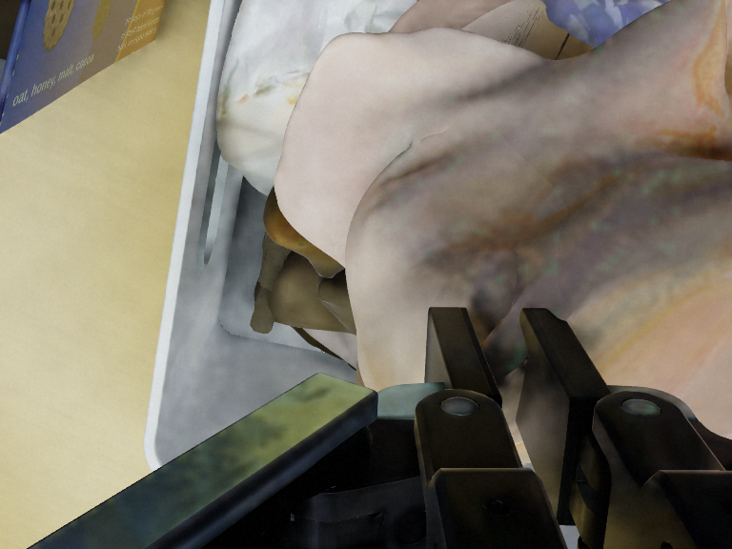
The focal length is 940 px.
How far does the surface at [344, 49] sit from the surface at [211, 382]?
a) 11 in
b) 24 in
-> a
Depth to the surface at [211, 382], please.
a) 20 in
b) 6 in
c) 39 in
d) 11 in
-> a
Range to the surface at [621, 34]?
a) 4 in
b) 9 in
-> b
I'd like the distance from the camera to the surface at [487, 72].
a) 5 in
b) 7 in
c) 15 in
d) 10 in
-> d
